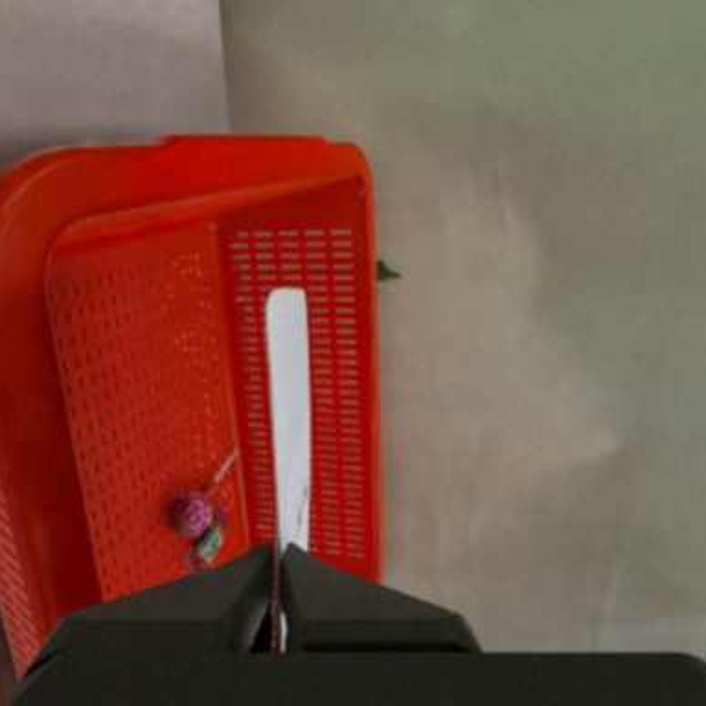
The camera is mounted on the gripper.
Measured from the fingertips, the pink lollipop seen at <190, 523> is 21.5 cm away.
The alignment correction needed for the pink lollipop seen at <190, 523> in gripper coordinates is 5.8 cm left and 8.0 cm down.
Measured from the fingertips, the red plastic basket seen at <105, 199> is 10.5 cm away.
